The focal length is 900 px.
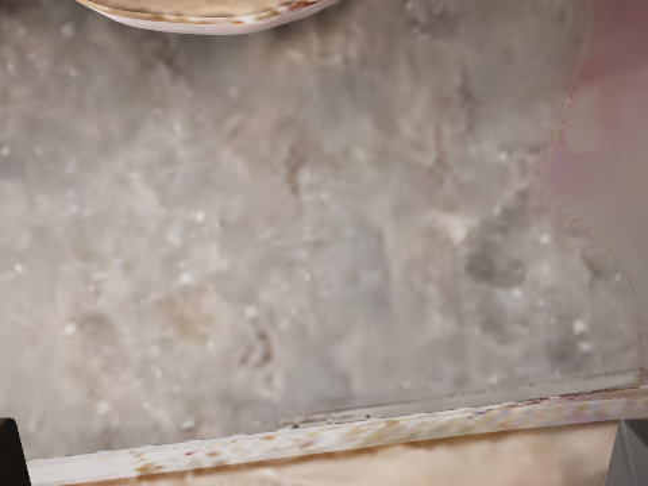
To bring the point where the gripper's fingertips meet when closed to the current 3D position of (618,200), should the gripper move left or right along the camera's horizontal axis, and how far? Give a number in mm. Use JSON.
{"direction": "right", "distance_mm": 59}

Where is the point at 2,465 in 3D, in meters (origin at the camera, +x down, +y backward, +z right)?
(0.024, -0.098, -0.035)

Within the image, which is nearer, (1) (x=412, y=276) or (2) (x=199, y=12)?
(2) (x=199, y=12)

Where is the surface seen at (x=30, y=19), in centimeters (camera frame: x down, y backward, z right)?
(-4.3, -17.1, -5.6)

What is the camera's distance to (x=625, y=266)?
180 millimetres

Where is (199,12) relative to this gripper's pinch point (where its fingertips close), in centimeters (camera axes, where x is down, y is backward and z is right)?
(-6.2, -3.7, -1.9)

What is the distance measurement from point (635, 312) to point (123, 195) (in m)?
0.105

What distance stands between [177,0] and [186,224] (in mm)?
49

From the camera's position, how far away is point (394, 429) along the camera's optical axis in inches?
7.04

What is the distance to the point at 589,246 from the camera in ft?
0.587

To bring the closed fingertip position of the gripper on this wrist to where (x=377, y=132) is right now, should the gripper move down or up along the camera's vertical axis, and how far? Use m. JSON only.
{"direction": "up", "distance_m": 0.047}

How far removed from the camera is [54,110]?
0.568ft

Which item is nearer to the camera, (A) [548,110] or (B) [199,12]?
(B) [199,12]

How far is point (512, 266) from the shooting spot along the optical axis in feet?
0.588

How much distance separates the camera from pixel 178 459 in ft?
0.580

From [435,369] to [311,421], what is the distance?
0.090ft

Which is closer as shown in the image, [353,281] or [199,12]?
[199,12]

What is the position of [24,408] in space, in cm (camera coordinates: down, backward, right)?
(3.3, -18.0, -6.0)

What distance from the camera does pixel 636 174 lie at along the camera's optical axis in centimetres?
17.8

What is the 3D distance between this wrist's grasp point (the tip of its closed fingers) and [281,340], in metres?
0.075

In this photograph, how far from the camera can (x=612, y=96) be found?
0.176 m

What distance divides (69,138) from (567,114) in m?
0.097

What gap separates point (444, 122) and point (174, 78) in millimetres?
53

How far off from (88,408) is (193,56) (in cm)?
7.3

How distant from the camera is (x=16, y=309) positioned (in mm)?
178
